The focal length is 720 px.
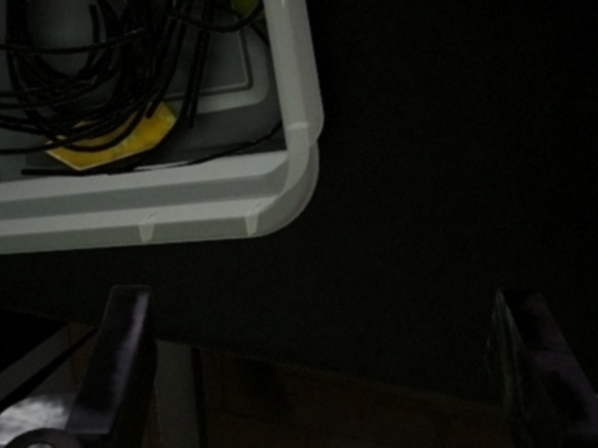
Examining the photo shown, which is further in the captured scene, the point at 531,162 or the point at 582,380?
the point at 531,162

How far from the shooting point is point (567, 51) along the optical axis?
43.8cm

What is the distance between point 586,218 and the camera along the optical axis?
465 mm

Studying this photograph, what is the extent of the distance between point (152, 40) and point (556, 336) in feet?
1.35

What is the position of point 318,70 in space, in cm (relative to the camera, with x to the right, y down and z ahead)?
(1.3, -10.4, 49.1)

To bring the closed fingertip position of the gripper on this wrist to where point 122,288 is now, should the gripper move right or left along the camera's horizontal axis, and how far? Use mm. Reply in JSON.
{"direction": "left", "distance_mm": 37}

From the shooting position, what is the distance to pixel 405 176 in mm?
495

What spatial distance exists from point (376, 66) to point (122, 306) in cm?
38.0

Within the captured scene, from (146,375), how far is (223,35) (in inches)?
15.20

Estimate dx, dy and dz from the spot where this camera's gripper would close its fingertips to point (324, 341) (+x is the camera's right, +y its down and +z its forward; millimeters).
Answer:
(15, 75, 413)

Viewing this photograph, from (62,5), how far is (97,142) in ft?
0.33

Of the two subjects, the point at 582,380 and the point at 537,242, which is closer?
the point at 582,380

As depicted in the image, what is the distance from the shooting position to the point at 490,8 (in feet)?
1.46

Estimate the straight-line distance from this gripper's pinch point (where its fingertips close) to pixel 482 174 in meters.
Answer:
0.36

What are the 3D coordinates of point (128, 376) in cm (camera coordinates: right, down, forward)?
(-2.6, 2.4, 11.1)

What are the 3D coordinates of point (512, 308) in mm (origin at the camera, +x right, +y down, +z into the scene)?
(37, 15, 127)

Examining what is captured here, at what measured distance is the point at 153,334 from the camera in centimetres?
13.6

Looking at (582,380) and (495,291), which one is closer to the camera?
(582,380)

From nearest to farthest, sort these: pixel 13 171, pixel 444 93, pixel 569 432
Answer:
pixel 569 432 → pixel 444 93 → pixel 13 171

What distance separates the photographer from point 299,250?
1.768 ft

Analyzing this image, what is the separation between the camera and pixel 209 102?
1.639 feet

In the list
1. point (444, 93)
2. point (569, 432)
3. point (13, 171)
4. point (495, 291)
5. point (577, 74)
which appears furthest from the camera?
point (13, 171)

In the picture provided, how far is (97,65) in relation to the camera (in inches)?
19.35

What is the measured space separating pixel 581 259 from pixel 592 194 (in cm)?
4.4

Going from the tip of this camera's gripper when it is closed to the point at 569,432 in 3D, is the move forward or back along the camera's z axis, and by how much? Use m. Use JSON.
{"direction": "back", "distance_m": 0.041}

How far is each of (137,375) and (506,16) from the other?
38.9 cm

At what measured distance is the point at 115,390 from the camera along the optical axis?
0.11 metres
